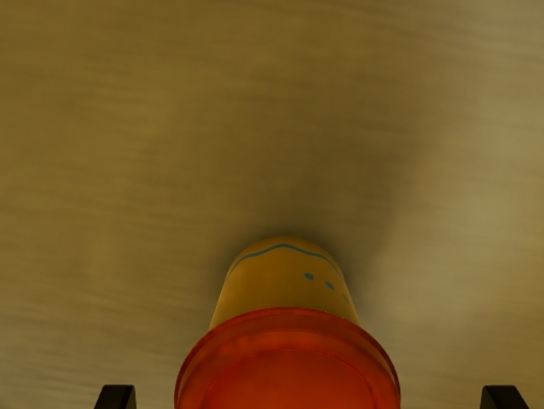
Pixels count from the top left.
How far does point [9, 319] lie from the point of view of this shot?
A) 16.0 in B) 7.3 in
B) 7.3 in

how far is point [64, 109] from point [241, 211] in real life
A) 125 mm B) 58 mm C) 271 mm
B) 58 mm

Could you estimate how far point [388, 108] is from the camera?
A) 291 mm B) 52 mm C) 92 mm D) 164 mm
D) 164 mm

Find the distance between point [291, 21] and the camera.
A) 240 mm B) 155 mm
B) 155 mm

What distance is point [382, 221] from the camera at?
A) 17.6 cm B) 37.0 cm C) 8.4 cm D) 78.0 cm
A) 17.6 cm

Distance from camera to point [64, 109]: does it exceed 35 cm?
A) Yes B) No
B) No

